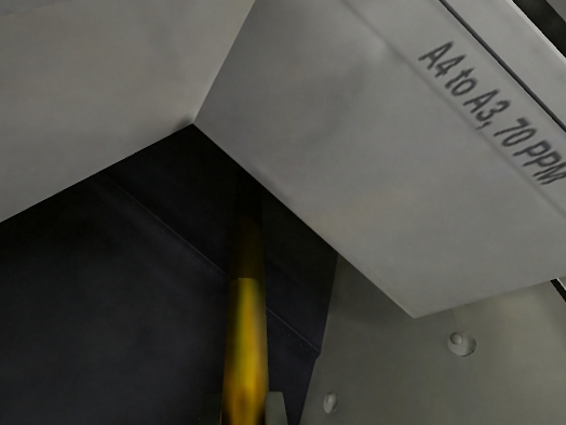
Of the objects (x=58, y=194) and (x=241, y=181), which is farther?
(x=241, y=181)

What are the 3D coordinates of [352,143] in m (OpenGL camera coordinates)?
(0.022, 0.024, -0.091)

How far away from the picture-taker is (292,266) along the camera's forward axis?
0.668ft

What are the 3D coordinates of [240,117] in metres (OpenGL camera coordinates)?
(-0.019, 0.038, -0.095)

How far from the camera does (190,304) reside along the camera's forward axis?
139mm

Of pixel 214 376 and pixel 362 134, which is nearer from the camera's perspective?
pixel 362 134

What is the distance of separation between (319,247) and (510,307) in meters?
0.13

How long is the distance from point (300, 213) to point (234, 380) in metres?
0.07

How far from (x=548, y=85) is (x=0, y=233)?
0.21 metres

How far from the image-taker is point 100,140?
0.174ft

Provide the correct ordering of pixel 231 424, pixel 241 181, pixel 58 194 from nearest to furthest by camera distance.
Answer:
pixel 231 424 < pixel 58 194 < pixel 241 181

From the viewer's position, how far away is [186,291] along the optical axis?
14.1 centimetres

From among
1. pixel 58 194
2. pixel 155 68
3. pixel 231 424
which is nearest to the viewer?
pixel 155 68

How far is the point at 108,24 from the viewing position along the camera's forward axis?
0.116 ft

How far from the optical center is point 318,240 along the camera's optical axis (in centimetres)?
24.6

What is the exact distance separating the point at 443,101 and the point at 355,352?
0.499ft

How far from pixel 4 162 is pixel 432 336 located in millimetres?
178

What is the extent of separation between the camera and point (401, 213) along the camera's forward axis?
0.10 m

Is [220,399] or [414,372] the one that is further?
[414,372]

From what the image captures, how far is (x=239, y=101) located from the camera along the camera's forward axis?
92 mm

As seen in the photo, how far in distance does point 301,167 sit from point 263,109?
0.03 meters

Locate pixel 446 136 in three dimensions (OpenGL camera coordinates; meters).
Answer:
(0.048, 0.023, -0.085)

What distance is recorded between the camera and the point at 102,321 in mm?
108
